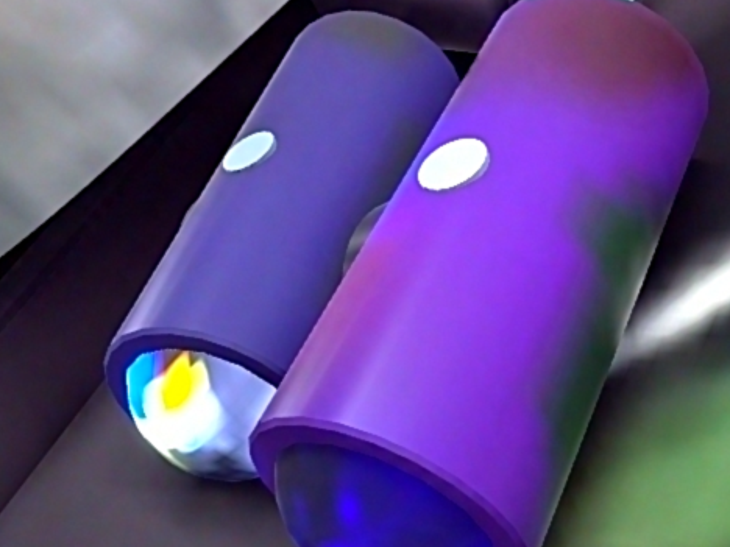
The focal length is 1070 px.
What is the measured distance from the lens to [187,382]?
0.181 metres

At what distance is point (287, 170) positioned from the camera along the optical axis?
0.668 feet

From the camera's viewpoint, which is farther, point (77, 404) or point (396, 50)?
point (77, 404)

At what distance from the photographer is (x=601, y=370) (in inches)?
6.22

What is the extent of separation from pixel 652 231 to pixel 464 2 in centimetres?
9.7

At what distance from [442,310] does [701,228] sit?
0.068m

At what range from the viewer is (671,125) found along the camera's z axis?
0.177 meters

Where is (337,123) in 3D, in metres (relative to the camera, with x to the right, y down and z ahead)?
(-0.005, -0.030, 0.213)

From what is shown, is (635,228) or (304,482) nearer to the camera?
(304,482)

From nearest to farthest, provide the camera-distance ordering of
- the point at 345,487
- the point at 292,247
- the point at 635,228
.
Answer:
the point at 345,487
the point at 635,228
the point at 292,247

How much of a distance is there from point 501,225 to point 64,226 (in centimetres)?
15.7

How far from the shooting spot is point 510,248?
0.152 meters

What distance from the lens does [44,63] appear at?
0.760 feet

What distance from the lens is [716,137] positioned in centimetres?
20.6

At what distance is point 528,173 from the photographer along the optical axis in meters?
0.160

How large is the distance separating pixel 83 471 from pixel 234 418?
3.23 inches

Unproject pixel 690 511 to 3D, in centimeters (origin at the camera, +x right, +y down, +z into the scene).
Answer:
(4.6, 3.4, 15.1)

